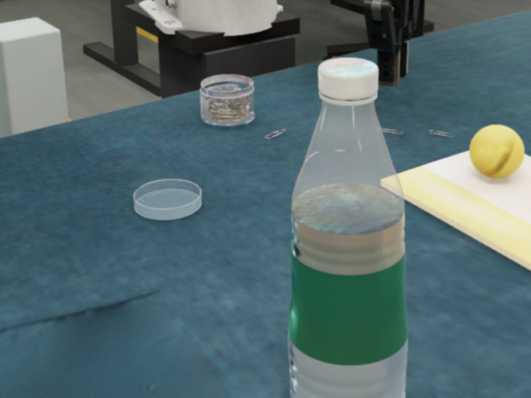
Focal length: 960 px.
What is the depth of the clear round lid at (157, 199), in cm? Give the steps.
Real size ≈ 6.2 cm
Endpoints: (133, 199), (201, 199)
Size in pixels = 201 − 133 = 68 px
Distance from the camera = focal length × real size ÷ size in pixels = 960 × 6.2 ÷ 68 = 87.5 cm
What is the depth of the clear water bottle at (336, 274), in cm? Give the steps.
Real size ≈ 6.2 cm
Endpoints: (291, 274), (404, 274)
Size in pixels = 404 − 291 = 113 px
Distance from the camera = focal length × real size ÷ size in pixels = 960 × 6.2 ÷ 113 = 52.7 cm
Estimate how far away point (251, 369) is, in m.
0.62
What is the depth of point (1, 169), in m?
0.91
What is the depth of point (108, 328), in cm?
66.4
